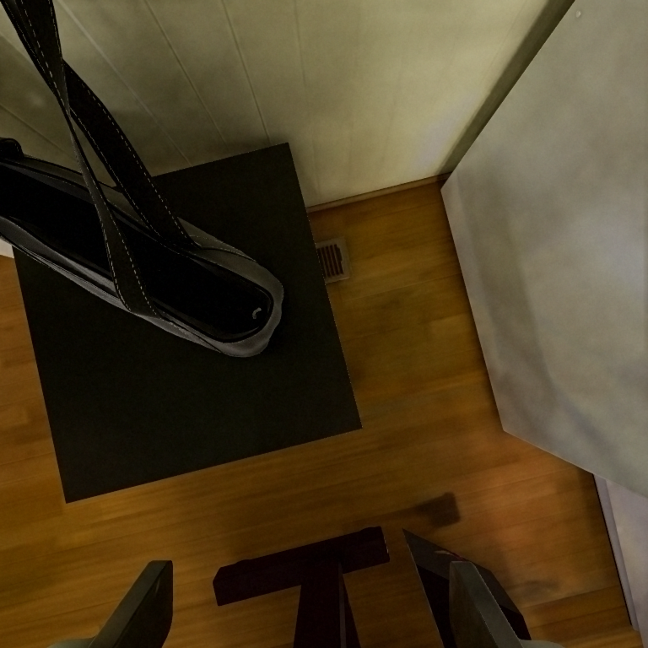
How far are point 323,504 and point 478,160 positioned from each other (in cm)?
98.6

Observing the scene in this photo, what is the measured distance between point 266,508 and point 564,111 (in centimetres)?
114.1

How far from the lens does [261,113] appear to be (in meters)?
0.67

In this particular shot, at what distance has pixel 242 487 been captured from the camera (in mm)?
1125

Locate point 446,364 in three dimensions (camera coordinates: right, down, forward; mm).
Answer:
(362, 121, 1135)

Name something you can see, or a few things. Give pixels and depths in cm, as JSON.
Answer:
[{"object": "black bag", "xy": [153, 280], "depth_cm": 71.1}]

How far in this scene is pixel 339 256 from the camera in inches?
45.51

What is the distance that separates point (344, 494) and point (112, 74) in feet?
3.55

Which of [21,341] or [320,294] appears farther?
[21,341]

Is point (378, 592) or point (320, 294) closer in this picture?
point (320, 294)

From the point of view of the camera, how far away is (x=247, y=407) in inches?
27.50

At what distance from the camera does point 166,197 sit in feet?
2.37

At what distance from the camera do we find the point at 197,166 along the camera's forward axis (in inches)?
28.58

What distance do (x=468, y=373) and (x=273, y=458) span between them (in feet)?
2.05

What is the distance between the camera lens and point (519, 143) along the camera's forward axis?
693 millimetres

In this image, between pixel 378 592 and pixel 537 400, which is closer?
pixel 537 400

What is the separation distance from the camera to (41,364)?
2.329ft

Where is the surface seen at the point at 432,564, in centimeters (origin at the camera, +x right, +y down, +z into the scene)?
(27.2, 60.3, 96.6)
